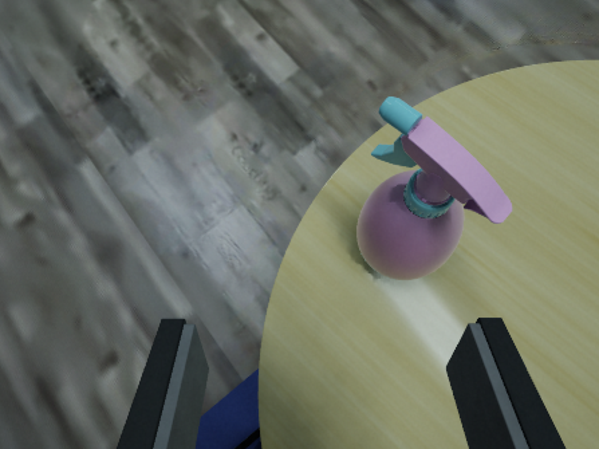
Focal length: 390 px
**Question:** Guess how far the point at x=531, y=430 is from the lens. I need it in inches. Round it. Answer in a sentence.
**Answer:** The camera is separated from the point at x=531, y=430 by 4 in.

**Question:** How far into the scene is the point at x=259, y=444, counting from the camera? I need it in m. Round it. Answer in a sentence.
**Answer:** Relative to the camera, the point at x=259, y=444 sits at a depth of 0.86 m.

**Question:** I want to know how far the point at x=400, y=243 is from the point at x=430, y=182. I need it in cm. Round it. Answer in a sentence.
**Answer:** Going straight from the point at x=400, y=243 to the point at x=430, y=182 covers 7 cm.

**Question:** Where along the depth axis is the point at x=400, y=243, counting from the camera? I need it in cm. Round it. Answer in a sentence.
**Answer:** The estimated depth of the point at x=400, y=243 from the camera is 26 cm.

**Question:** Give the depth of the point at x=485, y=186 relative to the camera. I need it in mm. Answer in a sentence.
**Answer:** The camera is separated from the point at x=485, y=186 by 185 mm.

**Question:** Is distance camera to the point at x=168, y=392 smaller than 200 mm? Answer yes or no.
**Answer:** Yes

